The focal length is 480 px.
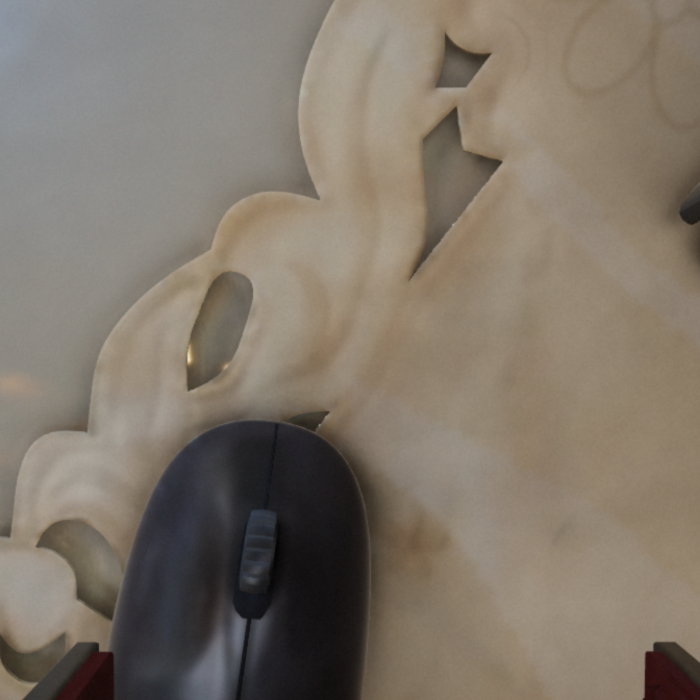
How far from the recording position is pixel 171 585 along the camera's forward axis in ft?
0.34

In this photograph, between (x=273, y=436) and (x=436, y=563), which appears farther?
(x=436, y=563)

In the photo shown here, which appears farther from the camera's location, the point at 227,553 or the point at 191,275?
the point at 191,275

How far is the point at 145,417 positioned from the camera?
131 mm

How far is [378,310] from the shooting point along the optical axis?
136mm

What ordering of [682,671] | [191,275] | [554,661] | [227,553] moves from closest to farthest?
1. [682,671]
2. [227,553]
3. [191,275]
4. [554,661]

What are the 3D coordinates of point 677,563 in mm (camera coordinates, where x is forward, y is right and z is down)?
(150, 100, 65)

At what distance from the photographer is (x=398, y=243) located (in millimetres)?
134

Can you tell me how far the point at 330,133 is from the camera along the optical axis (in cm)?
13.0

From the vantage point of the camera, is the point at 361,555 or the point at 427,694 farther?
the point at 427,694

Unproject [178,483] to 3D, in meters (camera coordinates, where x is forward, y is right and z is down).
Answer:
(0.114, -0.041, 0.032)

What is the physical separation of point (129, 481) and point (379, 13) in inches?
5.61

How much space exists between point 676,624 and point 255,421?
14.4cm

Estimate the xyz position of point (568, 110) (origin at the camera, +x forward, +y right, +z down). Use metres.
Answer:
(0.135, 0.060, -0.066)

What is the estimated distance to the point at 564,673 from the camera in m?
0.15

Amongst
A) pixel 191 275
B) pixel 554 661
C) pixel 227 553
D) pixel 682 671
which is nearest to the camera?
pixel 682 671

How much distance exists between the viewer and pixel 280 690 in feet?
0.34

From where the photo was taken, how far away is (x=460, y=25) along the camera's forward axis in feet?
0.43

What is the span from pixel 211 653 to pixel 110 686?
0.096 feet

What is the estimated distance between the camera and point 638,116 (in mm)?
137

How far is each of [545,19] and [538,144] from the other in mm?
33

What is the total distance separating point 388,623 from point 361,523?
0.145 ft
